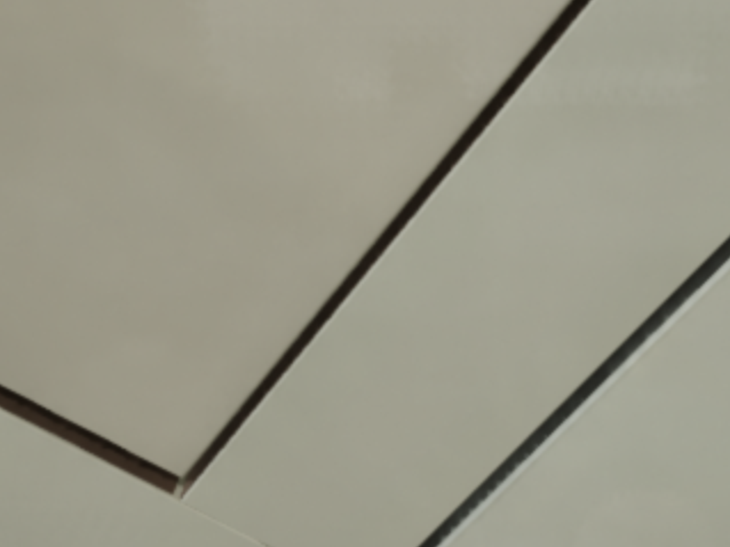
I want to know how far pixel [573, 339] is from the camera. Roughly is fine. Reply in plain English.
15 cm from the camera.
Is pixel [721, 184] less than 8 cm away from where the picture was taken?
no
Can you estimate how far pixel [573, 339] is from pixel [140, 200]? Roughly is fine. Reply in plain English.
About 7 cm apart.
